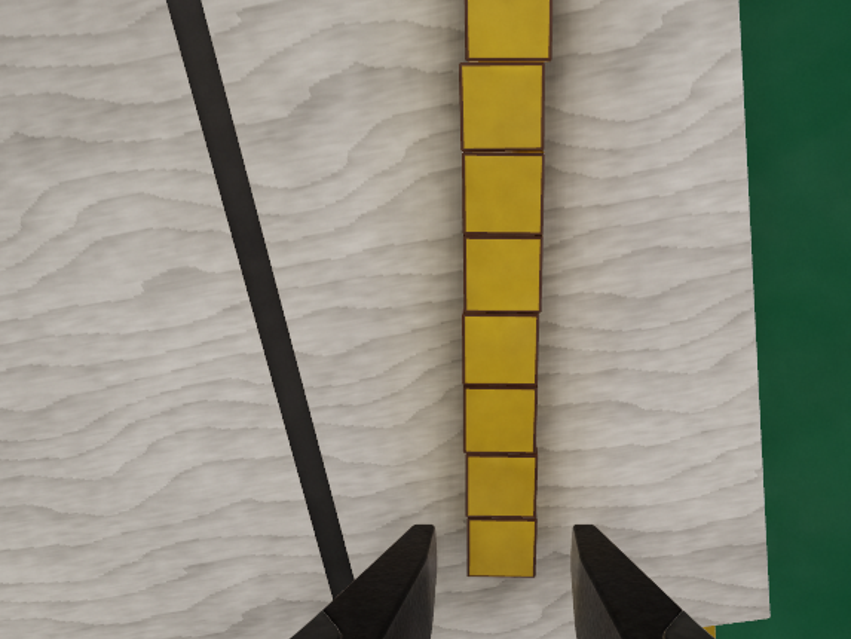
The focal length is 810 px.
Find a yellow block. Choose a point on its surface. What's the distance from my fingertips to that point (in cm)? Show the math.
Where the fingertips would meet: at (503, 535), depth: about 15.1 cm
Yellow block: at (501, 547), depth: about 16.2 cm
Ahead = object depth - fingertip depth = 16.2 - 15.1 = 1.1 cm
Right of the fingertips: about -0.1 cm
Down from the fingertips: about 0.5 cm
Distance = sqrt(ahead^2 + right^2 + down^2) = sqrt(1.1^2 + (-0.1)^2 + 0.5^2) = 1.2 cm
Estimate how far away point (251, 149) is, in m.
0.148
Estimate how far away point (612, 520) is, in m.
0.176
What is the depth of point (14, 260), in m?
0.155
